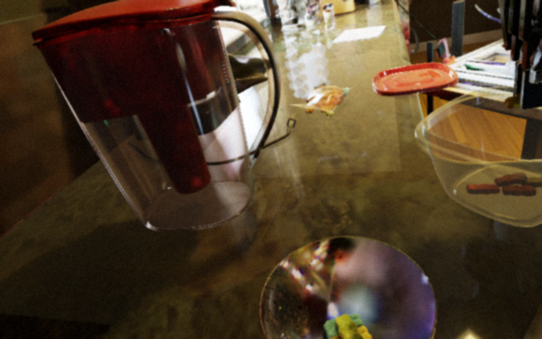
Distance (the red plastic lid at (431, 80), the green gummy sweet at (332, 327)) (centimetres):
57.7
width across the water filter pitcher at (169, 179) (centimetres):
21.6
lens-to-white paper sheet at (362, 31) distance (centimetres):
122.6
the water filter pitcher at (169, 179)–the white paper sheet at (362, 31) distance (centimetres):
106.5
the red plastic lid at (431, 80) camera range (centimetres):
68.5
